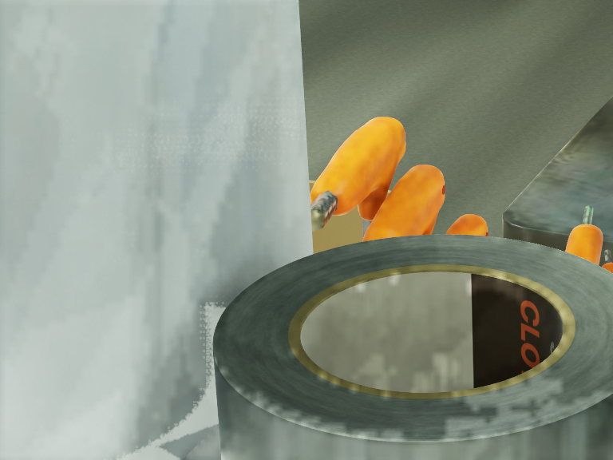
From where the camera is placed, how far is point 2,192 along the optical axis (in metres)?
0.593

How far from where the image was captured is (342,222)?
209.7cm

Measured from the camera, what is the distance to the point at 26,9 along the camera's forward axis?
0.590 meters

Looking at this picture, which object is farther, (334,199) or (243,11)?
(334,199)

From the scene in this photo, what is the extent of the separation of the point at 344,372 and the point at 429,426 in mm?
92

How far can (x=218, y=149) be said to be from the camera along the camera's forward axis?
69.6 centimetres

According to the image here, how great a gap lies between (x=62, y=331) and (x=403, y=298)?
12.5 centimetres

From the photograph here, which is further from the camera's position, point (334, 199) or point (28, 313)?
point (334, 199)

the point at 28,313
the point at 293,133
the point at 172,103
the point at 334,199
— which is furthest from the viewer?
the point at 334,199

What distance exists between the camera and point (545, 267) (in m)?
0.702

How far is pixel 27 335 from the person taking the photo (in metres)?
0.614

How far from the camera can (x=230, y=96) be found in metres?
0.698

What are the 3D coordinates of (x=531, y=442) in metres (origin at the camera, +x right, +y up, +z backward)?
(0.061, -0.057, -0.618)

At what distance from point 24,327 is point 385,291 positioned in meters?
0.137

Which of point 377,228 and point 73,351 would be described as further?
point 377,228

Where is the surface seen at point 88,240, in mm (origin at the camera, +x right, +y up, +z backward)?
(-60, -3, -635)

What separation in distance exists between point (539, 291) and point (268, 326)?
0.270 ft

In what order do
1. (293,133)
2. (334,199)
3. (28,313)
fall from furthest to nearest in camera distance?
(334,199) → (293,133) → (28,313)

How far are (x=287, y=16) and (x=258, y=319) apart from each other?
0.104m

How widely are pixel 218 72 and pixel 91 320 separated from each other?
92 millimetres

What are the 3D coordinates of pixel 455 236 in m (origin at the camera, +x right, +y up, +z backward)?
(0.047, -0.002, -0.725)

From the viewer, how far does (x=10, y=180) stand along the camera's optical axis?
595 mm

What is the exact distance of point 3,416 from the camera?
0.610 meters
